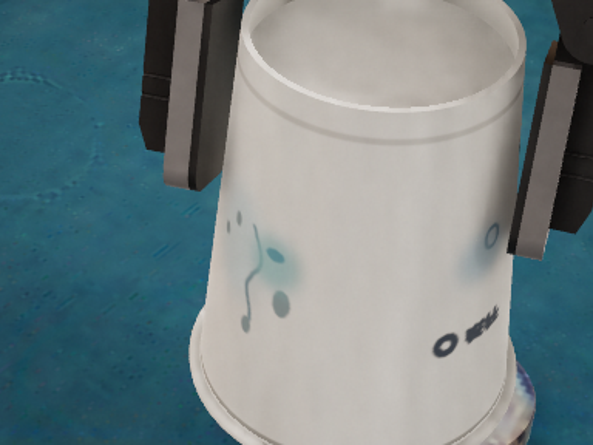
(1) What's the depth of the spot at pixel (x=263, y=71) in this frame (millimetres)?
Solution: About 253 millimetres
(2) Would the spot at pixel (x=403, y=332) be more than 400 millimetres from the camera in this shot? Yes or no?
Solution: No
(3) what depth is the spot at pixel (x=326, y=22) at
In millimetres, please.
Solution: About 277 millimetres
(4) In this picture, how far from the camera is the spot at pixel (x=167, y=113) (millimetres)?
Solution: About 275 millimetres
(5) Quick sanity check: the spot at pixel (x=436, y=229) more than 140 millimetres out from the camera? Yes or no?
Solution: Yes
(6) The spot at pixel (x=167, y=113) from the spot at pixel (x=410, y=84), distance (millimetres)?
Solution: About 48 millimetres
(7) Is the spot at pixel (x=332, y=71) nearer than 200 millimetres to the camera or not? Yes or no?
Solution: No
